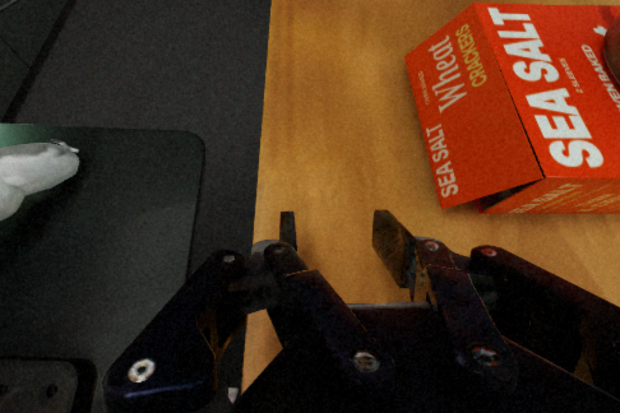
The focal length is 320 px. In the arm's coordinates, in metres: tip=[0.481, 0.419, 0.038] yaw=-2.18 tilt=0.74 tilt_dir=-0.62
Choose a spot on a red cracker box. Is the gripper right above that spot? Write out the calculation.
Red cracker box: pixel (519, 105)
Going straight down, the gripper lands at: (321, 242)
Error right in the image ≈ 0.111 m
Error up in the image ≈ 0.063 m
Image right, in the arm's axes = (cos(yaw), sin(yaw)) = (cos(-2.18), sin(-2.18)) = (-0.572, -0.820)
Image up, in the arm's axes = (-sin(yaw), cos(yaw)) = (0.820, -0.572)
Move = error right × image right + error up × image up = 0.111 × (-0.572, -0.820) + 0.063 × (0.820, -0.572) = (-0.012, -0.127) m
Goal = tip + move = (0.481, 0.419) + (-0.012, -0.127) = (0.469, 0.292) m
Length of the move = √((-0.012)² + (-0.127)²) = 0.128 m
Lined up (within 0.02 m)? 0.128 ≥ 0.02, so no
